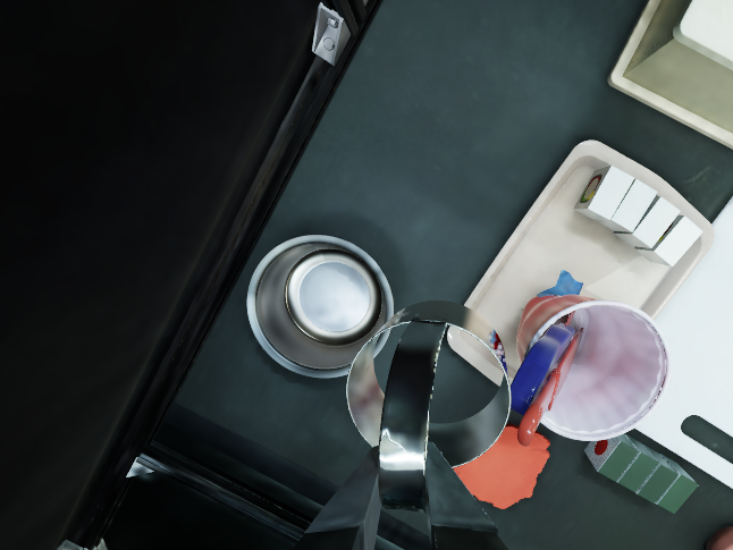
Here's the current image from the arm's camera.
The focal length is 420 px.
Operator: Which is the far one, the metal bowl at pixel (316,310) or the white block at pixel (655,227)? Reply in plain English.
Robot: The metal bowl sits farther back.
Operator: The spot at (215,130) or the small silver container at pixel (399,433): which one is nearer the camera? Reply in plain English.
Robot: The small silver container at pixel (399,433) is closest.
Operator: What's the additional depth of the spot at (653,95) compared with the spot at (213,30)? Reply in plain English.
Robot: Just about 0.076 metres.
